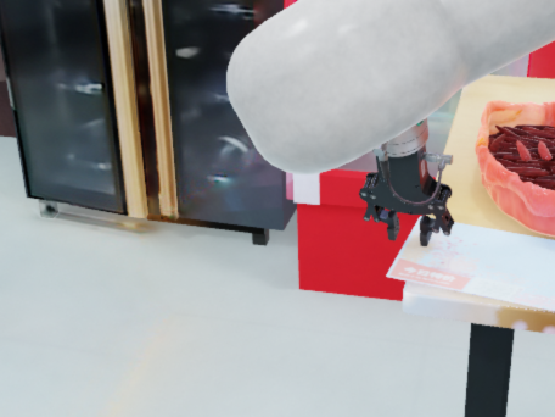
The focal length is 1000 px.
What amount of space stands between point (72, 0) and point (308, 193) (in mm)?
715

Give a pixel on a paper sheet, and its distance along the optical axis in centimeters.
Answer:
(539, 274), 102.1 centimeters

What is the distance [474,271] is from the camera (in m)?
1.03

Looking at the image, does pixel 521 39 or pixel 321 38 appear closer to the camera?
pixel 321 38

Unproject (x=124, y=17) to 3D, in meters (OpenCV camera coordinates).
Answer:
(-0.349, -0.435, 2.271)

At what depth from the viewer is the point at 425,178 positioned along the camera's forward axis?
1.00m

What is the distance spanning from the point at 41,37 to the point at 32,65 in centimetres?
8.5

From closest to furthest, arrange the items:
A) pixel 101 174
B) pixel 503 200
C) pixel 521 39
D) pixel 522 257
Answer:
pixel 521 39 → pixel 522 257 → pixel 503 200 → pixel 101 174

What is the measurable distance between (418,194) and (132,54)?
1449mm

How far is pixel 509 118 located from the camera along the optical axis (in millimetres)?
1282

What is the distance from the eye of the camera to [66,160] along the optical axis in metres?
2.54

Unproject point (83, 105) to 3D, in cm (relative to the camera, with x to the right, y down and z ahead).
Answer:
(-47.6, -25.2, 243.8)

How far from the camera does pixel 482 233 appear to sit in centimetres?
109.5

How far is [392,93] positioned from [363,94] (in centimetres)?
1.5

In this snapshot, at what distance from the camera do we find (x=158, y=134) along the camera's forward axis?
2378 millimetres

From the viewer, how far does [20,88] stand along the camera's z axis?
8.121ft

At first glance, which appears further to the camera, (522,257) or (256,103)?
(522,257)

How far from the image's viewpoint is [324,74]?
0.50 m
